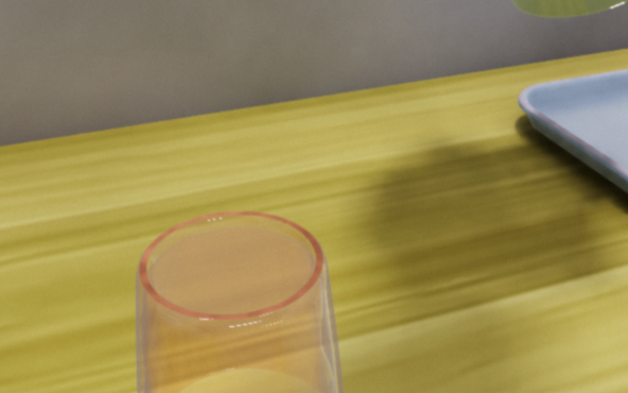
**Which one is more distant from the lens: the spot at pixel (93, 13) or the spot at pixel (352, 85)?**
The spot at pixel (352, 85), I'd say.

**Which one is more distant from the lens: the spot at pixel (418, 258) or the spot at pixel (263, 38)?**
The spot at pixel (263, 38), I'd say.

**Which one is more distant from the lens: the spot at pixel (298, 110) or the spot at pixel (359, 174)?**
The spot at pixel (298, 110), I'd say.

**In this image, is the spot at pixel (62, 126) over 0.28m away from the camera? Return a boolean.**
True

